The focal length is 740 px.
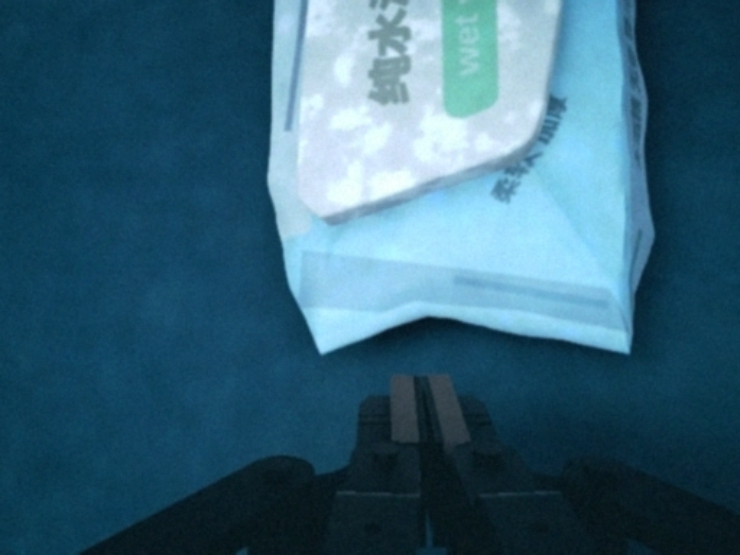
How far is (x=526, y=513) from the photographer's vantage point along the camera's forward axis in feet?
0.33

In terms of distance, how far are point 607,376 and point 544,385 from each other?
0.063 feet

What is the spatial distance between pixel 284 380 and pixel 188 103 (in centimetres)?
12.4

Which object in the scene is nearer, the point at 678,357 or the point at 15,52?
the point at 678,357

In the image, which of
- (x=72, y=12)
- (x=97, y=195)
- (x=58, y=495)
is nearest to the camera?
(x=58, y=495)

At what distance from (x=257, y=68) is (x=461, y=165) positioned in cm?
12.6

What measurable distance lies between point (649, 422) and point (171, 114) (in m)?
0.22

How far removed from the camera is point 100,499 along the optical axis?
0.901ft

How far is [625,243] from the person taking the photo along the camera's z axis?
7.80 inches

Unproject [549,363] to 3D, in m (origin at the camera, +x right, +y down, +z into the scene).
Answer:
(0.056, 0.027, 0.231)

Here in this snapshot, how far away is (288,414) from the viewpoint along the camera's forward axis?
25.7cm

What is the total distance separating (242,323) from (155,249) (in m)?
0.05

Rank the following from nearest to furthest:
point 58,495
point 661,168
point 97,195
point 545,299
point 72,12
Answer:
point 545,299
point 661,168
point 58,495
point 97,195
point 72,12

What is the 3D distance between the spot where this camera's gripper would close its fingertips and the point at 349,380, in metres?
0.09

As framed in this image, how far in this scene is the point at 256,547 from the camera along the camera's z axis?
0.396 ft

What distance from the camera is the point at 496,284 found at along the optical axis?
0.21 metres

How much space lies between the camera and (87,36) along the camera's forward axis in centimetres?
33.1

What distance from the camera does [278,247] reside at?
0.27m

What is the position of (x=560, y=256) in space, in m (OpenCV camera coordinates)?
(0.052, -0.006, 0.204)

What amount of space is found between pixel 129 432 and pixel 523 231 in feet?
0.55

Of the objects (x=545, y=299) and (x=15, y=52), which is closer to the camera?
(x=545, y=299)

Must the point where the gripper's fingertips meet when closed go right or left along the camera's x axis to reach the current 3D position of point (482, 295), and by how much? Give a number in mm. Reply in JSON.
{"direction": "right", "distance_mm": 20}

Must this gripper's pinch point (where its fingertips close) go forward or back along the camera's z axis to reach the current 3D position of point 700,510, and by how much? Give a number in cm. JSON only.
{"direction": "back", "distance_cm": 5.6}

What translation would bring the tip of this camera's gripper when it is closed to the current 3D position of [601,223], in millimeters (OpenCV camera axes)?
(51, -48, 32)

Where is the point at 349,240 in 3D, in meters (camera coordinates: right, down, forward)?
(-0.006, -0.011, 0.224)

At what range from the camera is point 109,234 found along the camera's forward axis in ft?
0.99

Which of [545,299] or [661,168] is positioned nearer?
[545,299]
